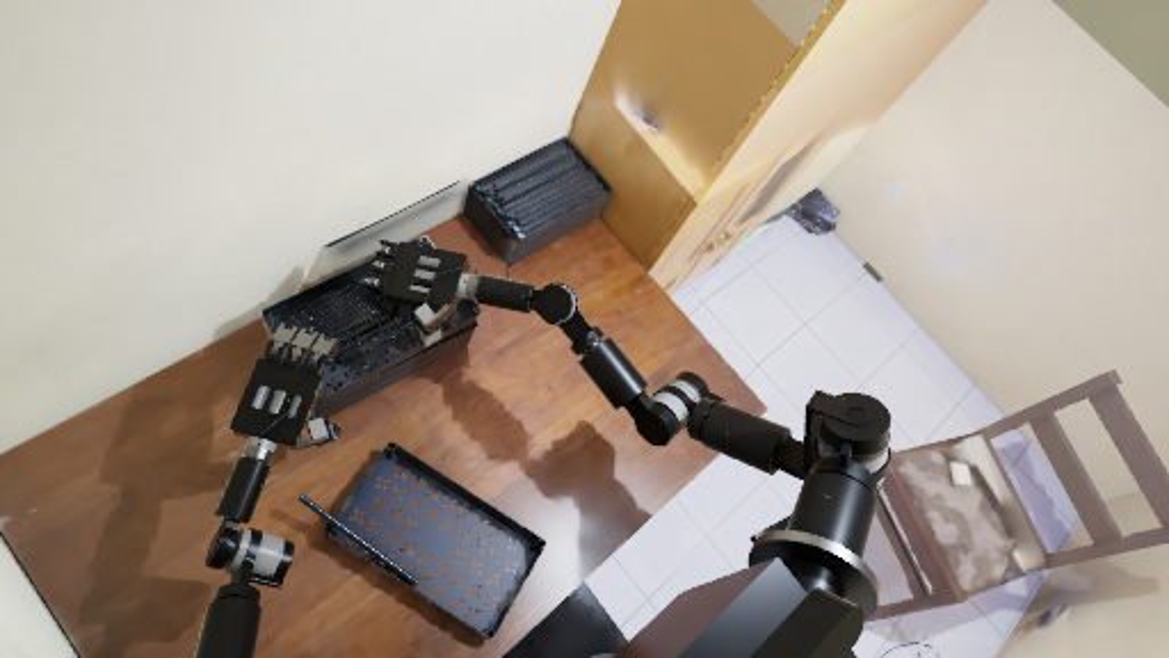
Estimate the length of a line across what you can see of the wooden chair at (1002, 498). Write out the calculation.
True size ~ 42.5 cm
Edge pixels: (982, 427), (1025, 575)
Size in pixels = sqrt((1025 - 982)**2 + (575 - 427)**2) = 154 px
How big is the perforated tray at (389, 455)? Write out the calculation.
True size ~ 35.7 cm
Edge pixels: (356, 486), (518, 591)
Size in pixels = sqrt((518 - 356)**2 + (591 - 486)**2) = 193 px
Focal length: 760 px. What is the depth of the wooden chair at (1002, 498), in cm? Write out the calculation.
Distance from the camera = focal length * true size / size in pixels = 760 * 42.5 / 154 = 209.7 cm
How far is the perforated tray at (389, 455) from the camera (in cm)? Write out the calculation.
Distance from the camera = focal length * true size / size in pixels = 760 * 35.7 / 193 = 140.6 cm
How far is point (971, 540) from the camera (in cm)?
209.4
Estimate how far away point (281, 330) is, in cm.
124.7
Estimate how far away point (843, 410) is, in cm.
108.0
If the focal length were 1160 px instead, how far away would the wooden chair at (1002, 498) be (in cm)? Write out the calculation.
Distance from the camera = focal length * true size / size in pixels = 1160 * 42.5 / 154 = 320.1 cm
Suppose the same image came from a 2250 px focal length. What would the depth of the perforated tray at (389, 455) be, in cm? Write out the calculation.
Distance from the camera = focal length * true size / size in pixels = 2250 * 35.7 / 193 = 416.2 cm
